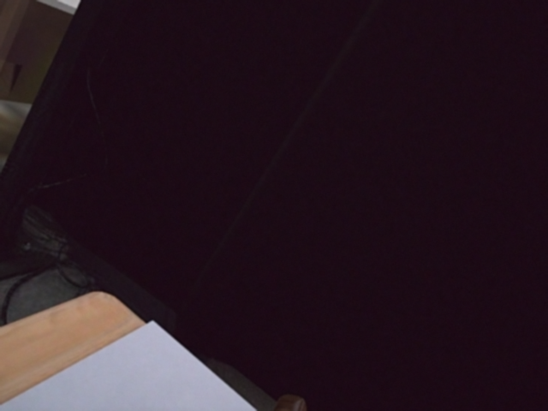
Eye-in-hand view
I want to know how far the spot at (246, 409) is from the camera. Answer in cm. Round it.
Around 54 cm.
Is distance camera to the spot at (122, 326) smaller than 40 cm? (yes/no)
No.
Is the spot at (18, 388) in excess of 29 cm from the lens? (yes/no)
Yes.
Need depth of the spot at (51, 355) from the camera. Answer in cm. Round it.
Around 48 cm.
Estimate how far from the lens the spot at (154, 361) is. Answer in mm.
Around 527 mm.
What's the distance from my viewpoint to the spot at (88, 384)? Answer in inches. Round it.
Around 18 in.
